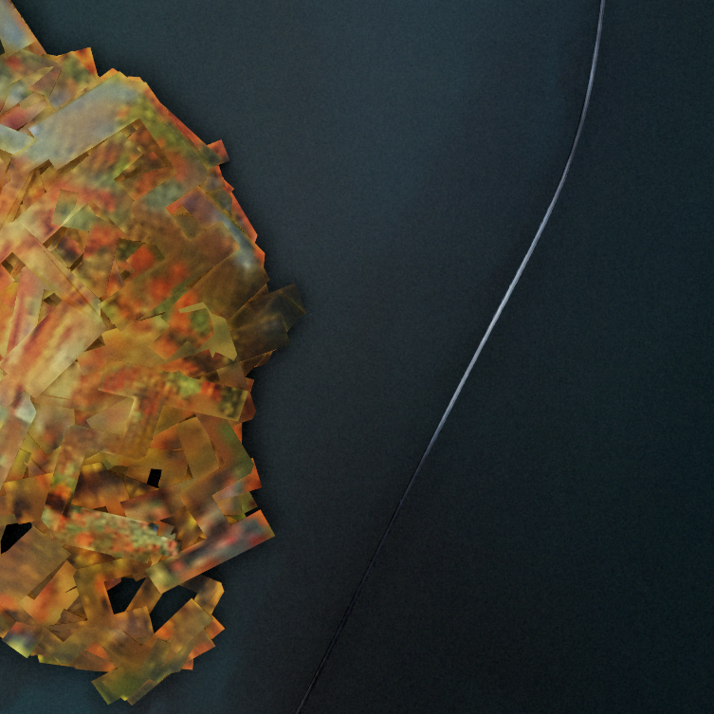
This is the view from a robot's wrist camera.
- please estimate depth for the silver wire @ (503, 303)
- About 17.7 cm.
- Tell me how far into the scene point (526, 399) sits, measured from the camera.
- About 18.3 cm.
- So how far away from us is point (374, 547) in this picture?
- About 18.8 cm.
- does the camera sit more than 20 cm from point (77, 430)
Write 1 for yes and 0 for no.
- 0
- Judge whether point (218, 295) lies more than 8 cm away from the camera. Write 1 for yes and 0 for no.
- 1
- Find the distance between point (190, 620) and the camera.
- About 18.8 cm.
- Distance of point (642, 512) from the lens?
- About 18.6 cm.
- distance camera point (207, 142)
- About 17.7 cm.
